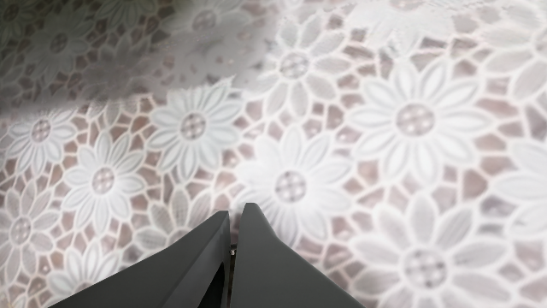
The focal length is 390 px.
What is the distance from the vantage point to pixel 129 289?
0.055 m

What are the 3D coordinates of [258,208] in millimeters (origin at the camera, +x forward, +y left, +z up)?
(97, 4, -14)

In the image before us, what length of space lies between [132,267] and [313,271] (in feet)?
0.099

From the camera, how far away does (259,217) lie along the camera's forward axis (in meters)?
0.087

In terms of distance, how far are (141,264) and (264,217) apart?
1.21 inches

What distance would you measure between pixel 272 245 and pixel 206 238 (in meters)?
0.019

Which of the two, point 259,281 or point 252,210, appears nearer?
point 259,281

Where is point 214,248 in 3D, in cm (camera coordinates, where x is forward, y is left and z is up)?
(8.3, 1.3, -2.0)

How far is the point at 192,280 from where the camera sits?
0.216 ft

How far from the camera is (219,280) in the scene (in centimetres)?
9.7

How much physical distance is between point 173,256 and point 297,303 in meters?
0.031

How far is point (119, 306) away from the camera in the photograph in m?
0.050

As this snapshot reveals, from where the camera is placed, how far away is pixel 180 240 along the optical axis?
78 millimetres

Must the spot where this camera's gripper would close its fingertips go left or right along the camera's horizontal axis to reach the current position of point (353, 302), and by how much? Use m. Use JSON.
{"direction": "right", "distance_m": 0.019}

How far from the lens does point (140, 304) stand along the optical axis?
0.051 meters

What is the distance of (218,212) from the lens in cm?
10.3

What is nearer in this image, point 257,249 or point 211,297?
point 257,249

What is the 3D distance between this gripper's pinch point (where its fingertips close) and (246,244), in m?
0.043

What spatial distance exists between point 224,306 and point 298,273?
5.1 centimetres

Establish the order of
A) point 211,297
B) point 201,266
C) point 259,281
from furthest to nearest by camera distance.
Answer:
point 211,297 → point 201,266 → point 259,281

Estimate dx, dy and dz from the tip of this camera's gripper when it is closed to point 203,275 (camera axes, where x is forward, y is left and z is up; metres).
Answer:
(-0.035, 0.003, -0.003)

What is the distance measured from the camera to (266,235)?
7.3 centimetres

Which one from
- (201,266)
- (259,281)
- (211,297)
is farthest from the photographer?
(211,297)

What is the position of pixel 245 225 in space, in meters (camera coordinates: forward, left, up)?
(0.080, 0.006, -0.015)
